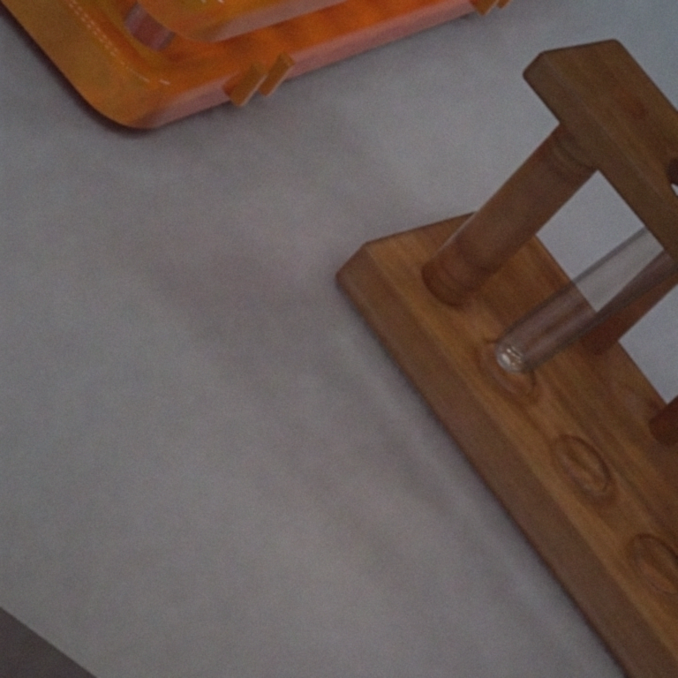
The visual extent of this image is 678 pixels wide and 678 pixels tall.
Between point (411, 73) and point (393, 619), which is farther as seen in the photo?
point (411, 73)

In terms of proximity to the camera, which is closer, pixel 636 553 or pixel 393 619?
pixel 393 619

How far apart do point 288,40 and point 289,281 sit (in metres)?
0.07

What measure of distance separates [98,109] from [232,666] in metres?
0.14

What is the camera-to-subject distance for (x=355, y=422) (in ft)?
1.49

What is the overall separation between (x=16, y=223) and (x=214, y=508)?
0.08 m

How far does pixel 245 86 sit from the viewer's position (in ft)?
1.60

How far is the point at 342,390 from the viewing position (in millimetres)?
459

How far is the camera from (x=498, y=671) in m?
0.43

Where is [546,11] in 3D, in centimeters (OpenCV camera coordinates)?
(6.6, -10.5, 63.6)

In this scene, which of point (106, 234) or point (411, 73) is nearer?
point (106, 234)

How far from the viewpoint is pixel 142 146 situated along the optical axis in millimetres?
472

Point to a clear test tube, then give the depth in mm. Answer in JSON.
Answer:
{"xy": [575, 315], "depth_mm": 457}

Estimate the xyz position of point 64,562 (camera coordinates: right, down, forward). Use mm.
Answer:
(-52, 43, 379)

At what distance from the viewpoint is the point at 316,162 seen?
1.672 feet

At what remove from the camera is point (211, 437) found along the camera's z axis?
42.4cm

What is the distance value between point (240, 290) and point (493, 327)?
0.07 m

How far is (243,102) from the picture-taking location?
493mm
